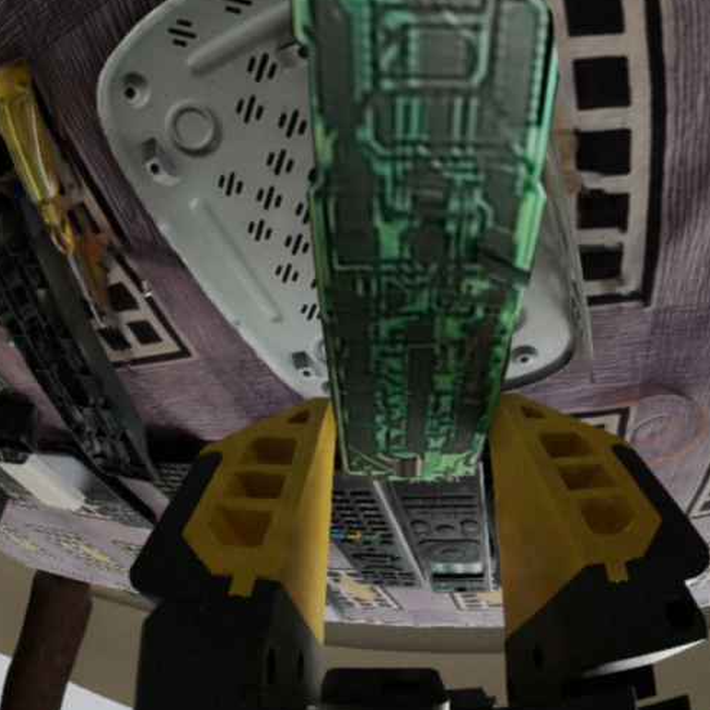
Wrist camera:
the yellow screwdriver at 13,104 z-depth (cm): 11.2
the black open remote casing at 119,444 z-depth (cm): 24.6
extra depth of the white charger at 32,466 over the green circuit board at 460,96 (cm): 23.0
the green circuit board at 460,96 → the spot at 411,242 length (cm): 2.9
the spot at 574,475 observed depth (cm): 9.1
